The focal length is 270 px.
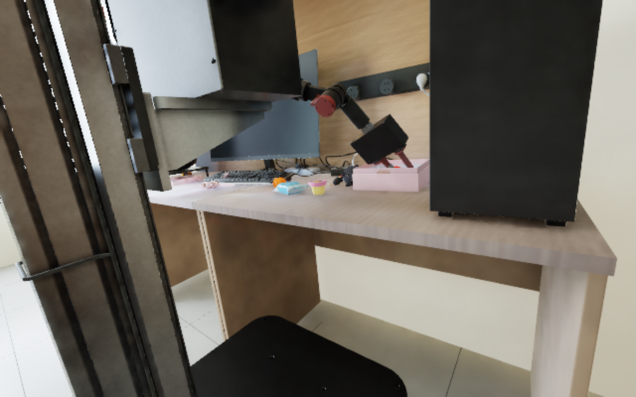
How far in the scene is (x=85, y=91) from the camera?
30.0 cm

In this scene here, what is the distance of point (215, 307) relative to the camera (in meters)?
1.575

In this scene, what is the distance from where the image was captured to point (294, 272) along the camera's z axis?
4.354 ft

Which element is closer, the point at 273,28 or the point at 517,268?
the point at 273,28

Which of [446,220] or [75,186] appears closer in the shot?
[75,186]

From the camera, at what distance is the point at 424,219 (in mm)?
528

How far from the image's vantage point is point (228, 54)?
0.349 meters

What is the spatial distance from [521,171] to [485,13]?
248mm

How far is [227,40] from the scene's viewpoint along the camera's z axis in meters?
0.347

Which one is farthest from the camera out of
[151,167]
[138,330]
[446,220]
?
[446,220]

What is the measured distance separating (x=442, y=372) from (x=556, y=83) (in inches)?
41.45

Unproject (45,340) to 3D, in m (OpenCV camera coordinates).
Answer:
(-1.436, 0.751, 1.424)

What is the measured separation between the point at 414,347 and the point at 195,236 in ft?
5.173

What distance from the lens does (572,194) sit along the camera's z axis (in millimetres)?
403

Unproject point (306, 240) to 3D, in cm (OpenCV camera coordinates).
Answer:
(-5.9, 21.7, 138.9)

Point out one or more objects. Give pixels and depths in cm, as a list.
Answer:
- computer tower [485,125]: 44.3 cm
- pink box [407,184]: 75.6 cm
- black keyboard [267,176]: 111.2 cm

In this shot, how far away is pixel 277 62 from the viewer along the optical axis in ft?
1.367

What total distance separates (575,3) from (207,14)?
1.561 ft
